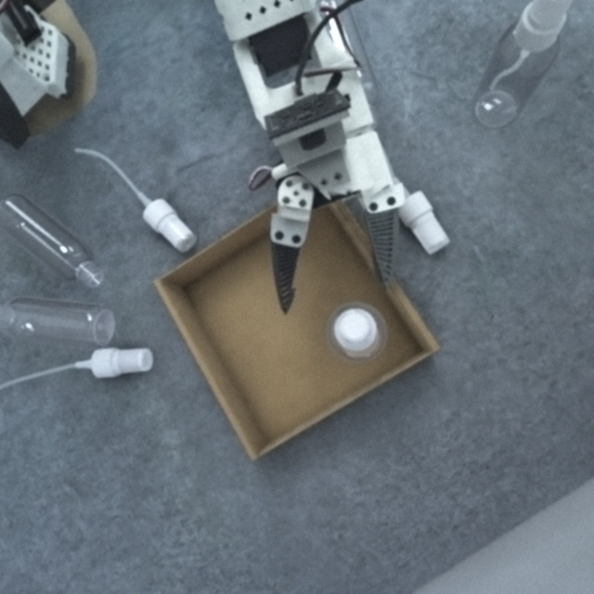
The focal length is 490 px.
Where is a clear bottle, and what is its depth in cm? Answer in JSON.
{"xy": [32, 221], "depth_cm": 40.4}
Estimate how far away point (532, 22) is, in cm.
27.5
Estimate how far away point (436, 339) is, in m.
0.372
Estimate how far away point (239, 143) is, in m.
0.419
